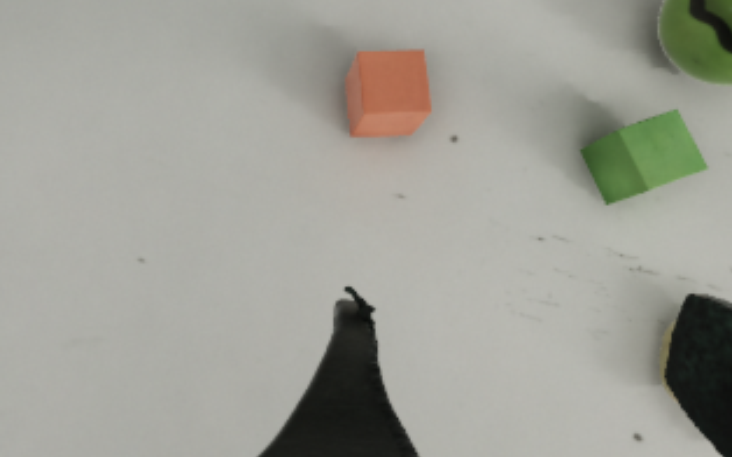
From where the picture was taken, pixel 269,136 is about 30.1 centimeters away.
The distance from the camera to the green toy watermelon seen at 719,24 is 30.5 centimeters.
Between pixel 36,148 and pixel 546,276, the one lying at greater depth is pixel 546,276.
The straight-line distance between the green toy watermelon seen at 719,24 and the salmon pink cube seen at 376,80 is 17.1 centimeters.
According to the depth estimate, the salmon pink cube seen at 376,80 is 28.1 centimeters from the camera.
